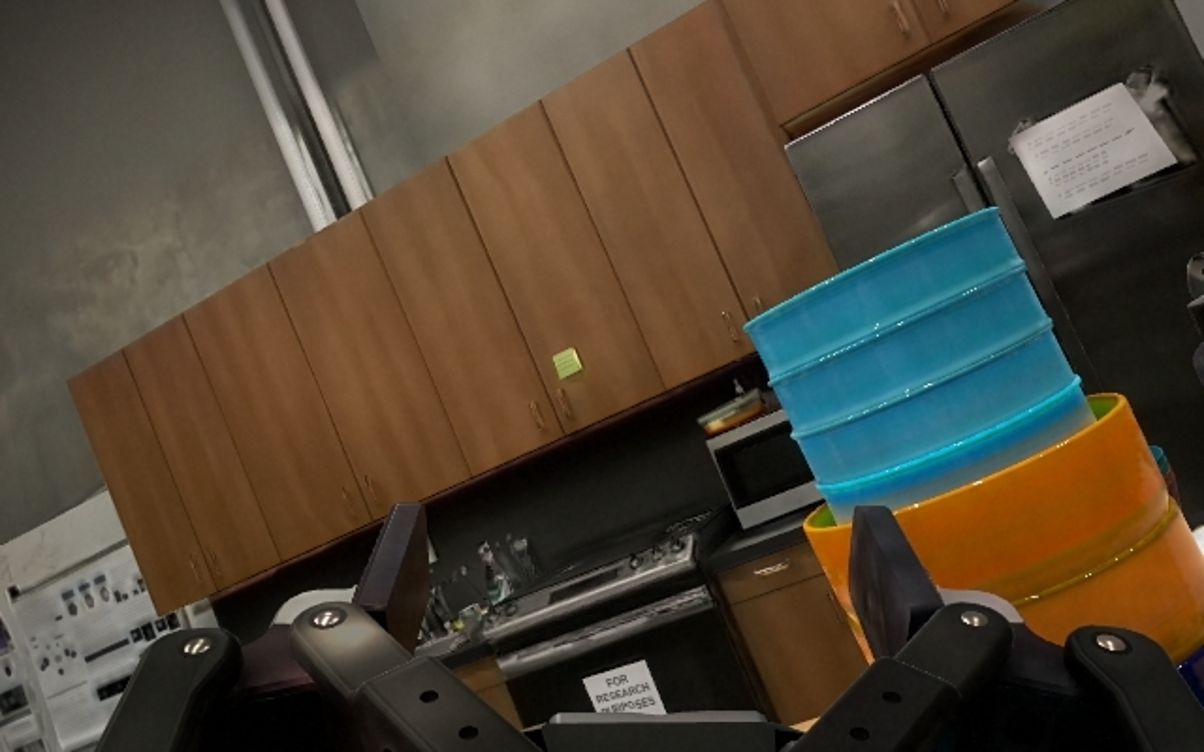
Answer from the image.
The light blue cup at (902, 292) measures 1.6 cm across.
From the viewpoint of this photo, the light blue cup at (902, 292) is 23.5 cm away.
The physical length of the light blue cup at (902, 292) comes to roughly 6.8 cm.
